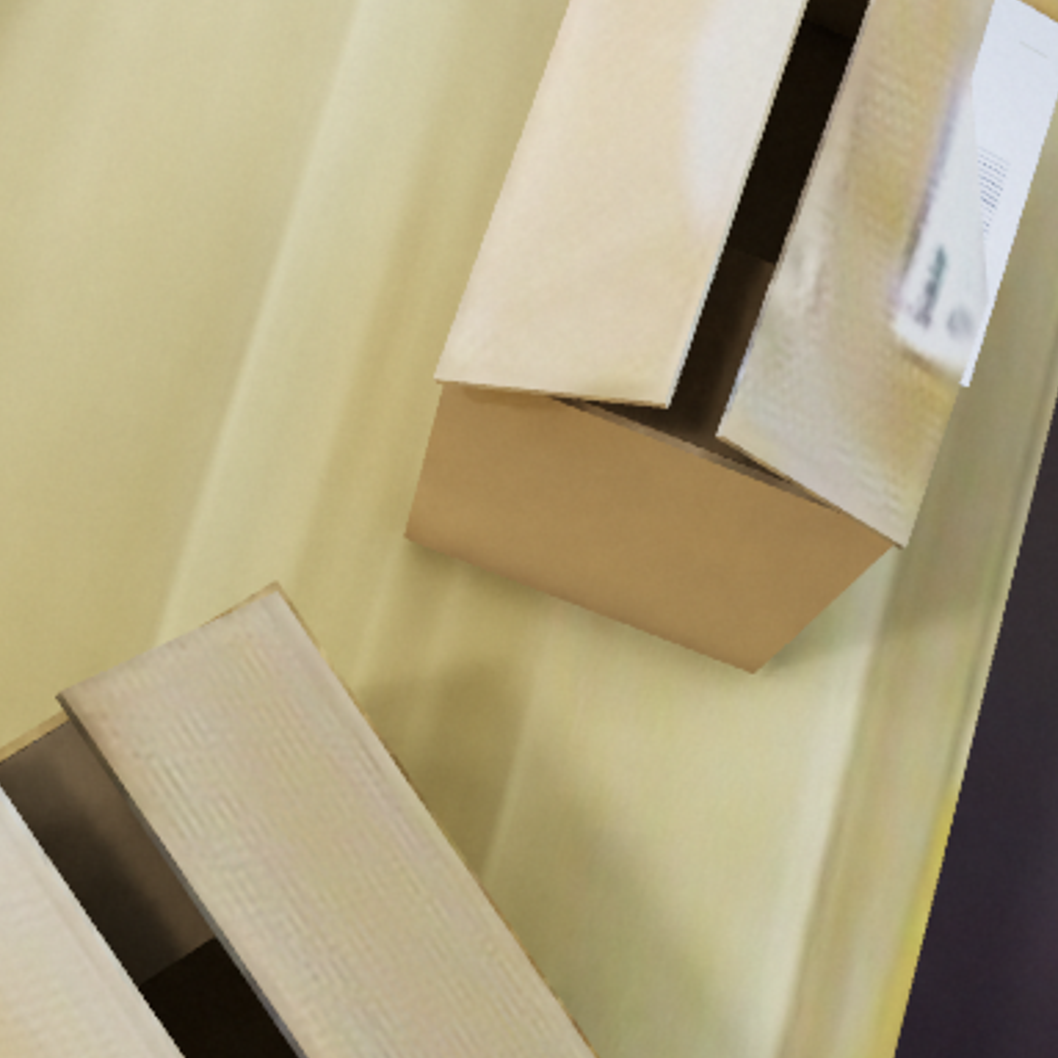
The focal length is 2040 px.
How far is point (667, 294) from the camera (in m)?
0.37
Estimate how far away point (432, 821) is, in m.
0.36
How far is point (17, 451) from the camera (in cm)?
49.6
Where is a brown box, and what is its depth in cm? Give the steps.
Location: (863, 161)
Endpoints: (544, 75), (1010, 245)
Size in the image = sqrt((1010 - 544)**2 + (245 - 75)**2) = 496 px
Physical size ~ 9.8 cm
Distance from the camera = focal length * physical size / size in the image = 2040 * 9.8 / 496 = 40.3 cm
